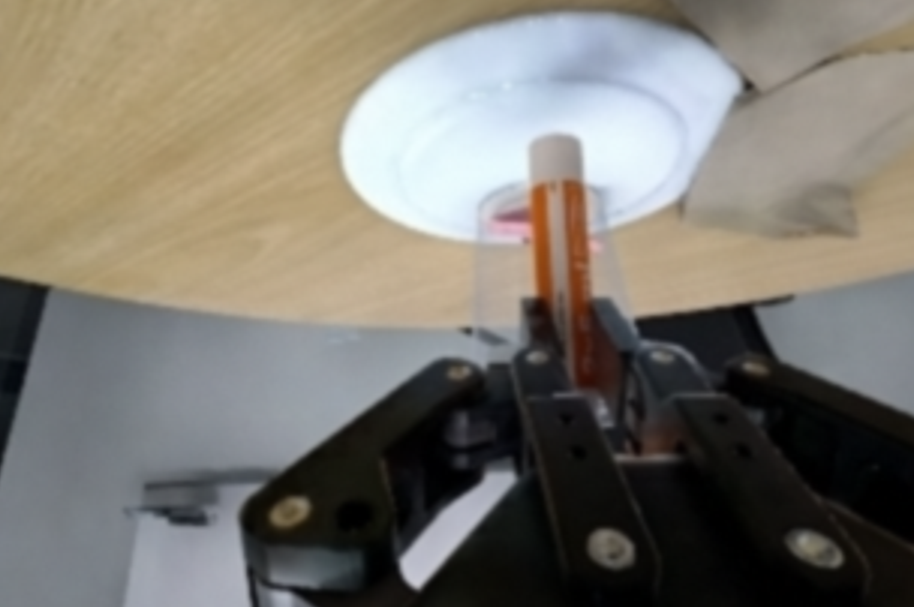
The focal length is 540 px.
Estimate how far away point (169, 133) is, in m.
0.238
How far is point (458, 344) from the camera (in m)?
1.405
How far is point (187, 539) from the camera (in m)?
1.482
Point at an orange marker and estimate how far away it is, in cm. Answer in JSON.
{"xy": [563, 223], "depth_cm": 16.8}
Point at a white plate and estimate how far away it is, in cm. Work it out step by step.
Position in the image: (470, 103)
Opposite edges: (339, 141), (726, 107)
Apparent size = sqrt((726 - 339)**2 + (141 - 107)**2) = 388 px
Real size ~ 16.6 cm
Depth = focal length * real size / apparent size = 540 * 16.6 / 388 = 23.1 cm
